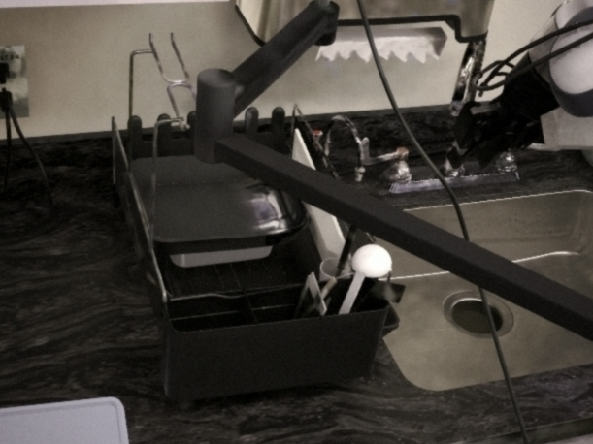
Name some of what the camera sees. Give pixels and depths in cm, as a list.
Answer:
- black utensil (343, 260): 116.0 cm
- faucet handle (402, 151): 157.4 cm
- white scoop (362, 263): 114.2 cm
- white serrated strip (399, 44): 133.8 cm
- grey utensil (318, 299): 108.8 cm

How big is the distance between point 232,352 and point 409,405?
10.27 inches

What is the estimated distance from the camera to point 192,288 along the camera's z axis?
1.33m

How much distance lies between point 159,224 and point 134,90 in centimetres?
27.1

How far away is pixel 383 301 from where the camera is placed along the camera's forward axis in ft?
3.74

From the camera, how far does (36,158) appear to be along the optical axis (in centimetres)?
132.7

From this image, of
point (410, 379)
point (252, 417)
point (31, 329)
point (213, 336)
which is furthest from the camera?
point (410, 379)

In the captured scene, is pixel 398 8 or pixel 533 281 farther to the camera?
pixel 398 8

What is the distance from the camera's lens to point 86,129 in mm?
1455

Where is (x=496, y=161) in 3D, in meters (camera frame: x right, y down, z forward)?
(0.345, -0.105, 1.662)

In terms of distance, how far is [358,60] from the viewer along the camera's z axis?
5.036 ft

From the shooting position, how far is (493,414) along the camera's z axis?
1212mm

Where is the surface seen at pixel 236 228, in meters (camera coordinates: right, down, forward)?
(-0.080, 0.008, 1.283)

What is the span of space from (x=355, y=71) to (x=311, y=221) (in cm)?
36.2

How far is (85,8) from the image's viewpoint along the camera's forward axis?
1.34 meters

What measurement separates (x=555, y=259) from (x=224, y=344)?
85.3 cm

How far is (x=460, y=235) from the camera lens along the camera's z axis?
163.7cm

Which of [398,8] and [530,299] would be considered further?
[398,8]
